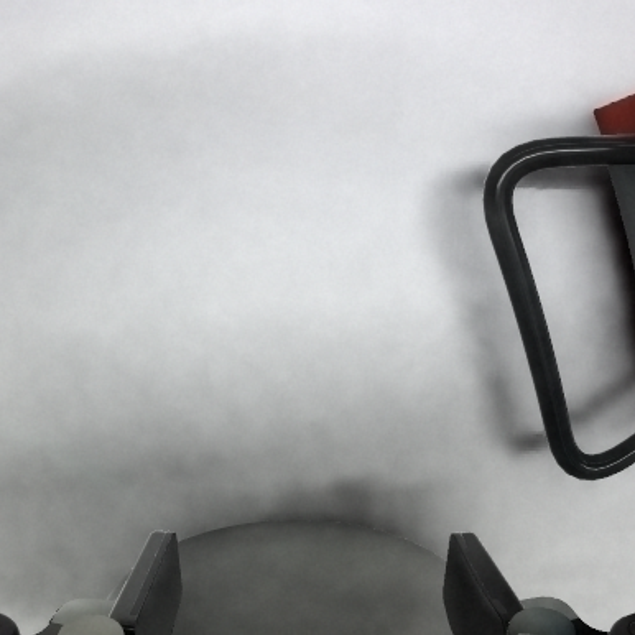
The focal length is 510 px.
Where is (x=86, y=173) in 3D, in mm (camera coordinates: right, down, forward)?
(-73, -45, 145)

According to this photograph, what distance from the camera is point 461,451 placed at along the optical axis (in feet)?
0.545

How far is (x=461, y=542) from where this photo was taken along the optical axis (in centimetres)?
11.1

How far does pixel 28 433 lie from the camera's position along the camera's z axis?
0.156m

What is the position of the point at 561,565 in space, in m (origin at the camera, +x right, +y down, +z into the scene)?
(0.102, 0.102, 0.178)

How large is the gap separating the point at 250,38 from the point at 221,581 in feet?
0.553

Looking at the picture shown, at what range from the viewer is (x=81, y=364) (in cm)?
15.4

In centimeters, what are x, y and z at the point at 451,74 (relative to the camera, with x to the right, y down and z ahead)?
(4.4, -7.7, 14.7)

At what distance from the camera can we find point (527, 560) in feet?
0.577

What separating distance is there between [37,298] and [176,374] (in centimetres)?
5.4

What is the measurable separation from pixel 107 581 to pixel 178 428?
0.246ft

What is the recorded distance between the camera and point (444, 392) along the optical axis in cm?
16.2

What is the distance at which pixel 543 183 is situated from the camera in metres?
0.154

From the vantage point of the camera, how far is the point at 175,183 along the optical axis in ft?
0.484

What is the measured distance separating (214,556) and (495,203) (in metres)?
0.136

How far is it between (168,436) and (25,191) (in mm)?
94

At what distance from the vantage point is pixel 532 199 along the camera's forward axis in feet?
0.507

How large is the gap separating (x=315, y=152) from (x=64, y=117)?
0.269ft
